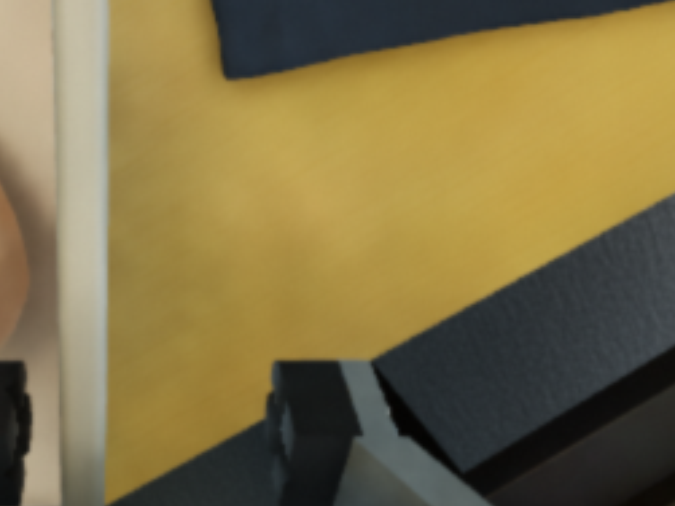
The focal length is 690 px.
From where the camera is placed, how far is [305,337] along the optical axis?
278 millimetres

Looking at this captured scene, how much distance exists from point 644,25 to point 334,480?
0.23 m

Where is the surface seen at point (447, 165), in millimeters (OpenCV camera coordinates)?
(35, -31, 276)

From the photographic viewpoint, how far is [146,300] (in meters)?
0.26

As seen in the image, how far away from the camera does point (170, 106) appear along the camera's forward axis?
0.24 metres

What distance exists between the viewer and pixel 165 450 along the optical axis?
0.27 meters

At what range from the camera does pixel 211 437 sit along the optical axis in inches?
10.97

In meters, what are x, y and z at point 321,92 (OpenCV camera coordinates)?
(-0.009, -0.056, 0.254)

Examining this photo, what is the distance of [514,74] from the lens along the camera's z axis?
0.27 metres

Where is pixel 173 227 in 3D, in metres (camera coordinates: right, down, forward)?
(-0.063, -0.010, 0.251)

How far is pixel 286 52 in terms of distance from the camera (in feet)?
0.78

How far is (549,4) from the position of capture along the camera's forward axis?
0.868 ft

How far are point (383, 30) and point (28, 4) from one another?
11.9 cm

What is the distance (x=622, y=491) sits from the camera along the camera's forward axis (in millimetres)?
343
